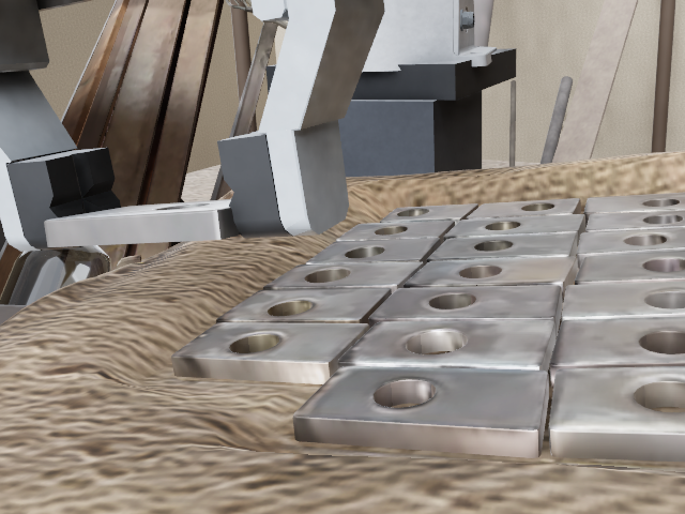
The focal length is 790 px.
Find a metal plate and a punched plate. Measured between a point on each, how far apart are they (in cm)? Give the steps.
Metal plate: at (64, 228), depth: about 14.3 cm
Punched plate: at (351, 402), depth: about 14.5 cm
Gap in the image plane: about 6.0 cm
Depth gap = 14.5 - 14.3 = 0.2 cm
Distance = sqrt(gap in the image plane^2 + depth gap^2) = sqrt(6.0^2 + 0.2^2) = 6.0 cm
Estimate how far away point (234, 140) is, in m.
0.13
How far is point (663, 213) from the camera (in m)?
0.25
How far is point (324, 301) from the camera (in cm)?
20.6
